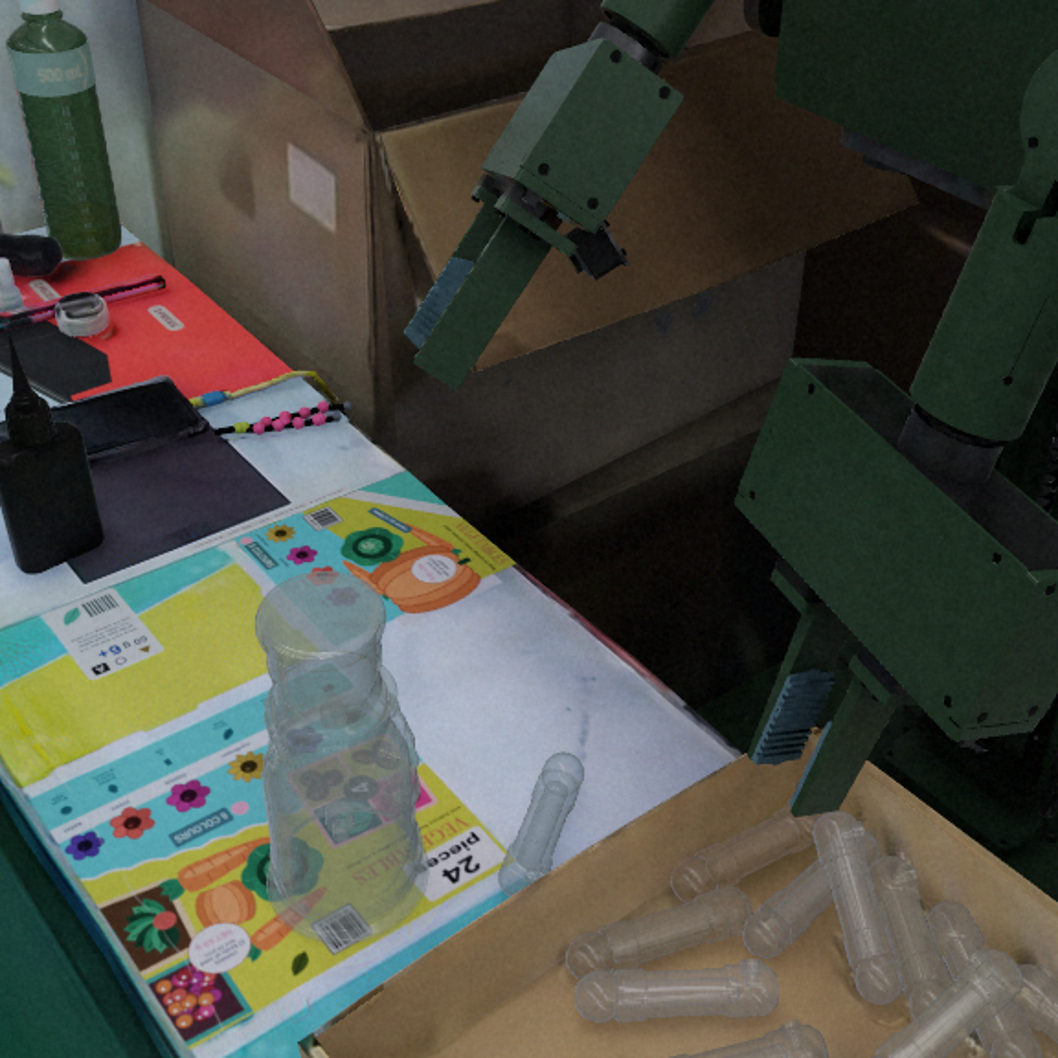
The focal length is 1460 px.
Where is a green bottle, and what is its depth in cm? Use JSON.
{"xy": [45, 46], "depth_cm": 116.1}
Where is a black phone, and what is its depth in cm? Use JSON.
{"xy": [100, 416], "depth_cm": 106.6}
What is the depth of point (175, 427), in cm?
105.9
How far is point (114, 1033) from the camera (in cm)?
69.6
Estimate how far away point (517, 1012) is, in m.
0.687
